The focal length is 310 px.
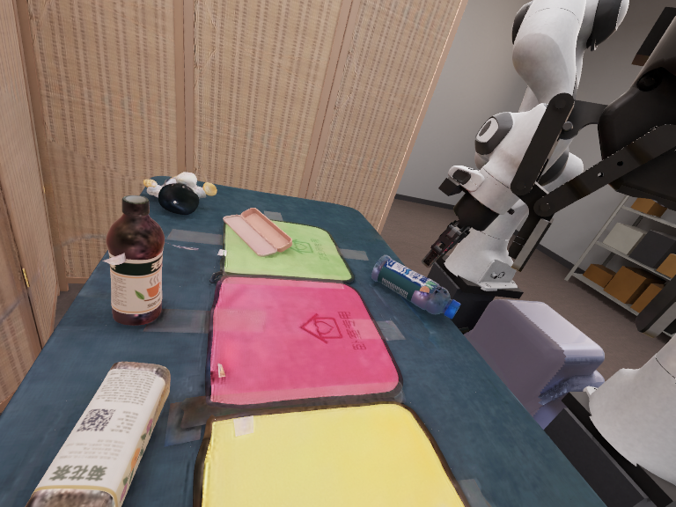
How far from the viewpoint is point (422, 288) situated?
681 millimetres

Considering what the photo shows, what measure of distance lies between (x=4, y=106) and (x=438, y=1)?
4.923 feet

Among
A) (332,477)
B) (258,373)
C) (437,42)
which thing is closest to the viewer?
(332,477)

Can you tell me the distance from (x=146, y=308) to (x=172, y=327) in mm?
49

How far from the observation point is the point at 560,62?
604mm

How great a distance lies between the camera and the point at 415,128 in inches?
58.91

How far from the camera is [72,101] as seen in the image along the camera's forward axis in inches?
44.35

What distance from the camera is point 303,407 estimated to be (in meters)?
0.412

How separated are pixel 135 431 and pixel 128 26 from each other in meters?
1.326

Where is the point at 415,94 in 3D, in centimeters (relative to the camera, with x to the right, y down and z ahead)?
(35.1, -72.4, 141.2)

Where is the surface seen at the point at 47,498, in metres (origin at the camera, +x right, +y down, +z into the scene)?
(-0.216, 0.183, 0.231)

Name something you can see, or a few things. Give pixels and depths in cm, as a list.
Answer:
- clear tape [213, 238]: 73.2 cm
- blue drink bottle [432, 302]: 67.0 cm
- green cloth [317, 244]: 84.9 cm
- dark brown bottle [143, 260]: 40.8 cm
- pink case [258, 234]: 78.5 cm
- pink cloth [255, 327]: 51.2 cm

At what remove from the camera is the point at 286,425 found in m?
0.384

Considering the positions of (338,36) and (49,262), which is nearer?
(338,36)

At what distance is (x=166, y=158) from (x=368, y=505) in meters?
1.398

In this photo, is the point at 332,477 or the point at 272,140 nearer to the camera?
the point at 332,477

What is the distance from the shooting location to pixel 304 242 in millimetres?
837

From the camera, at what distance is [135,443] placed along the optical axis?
0.933 ft
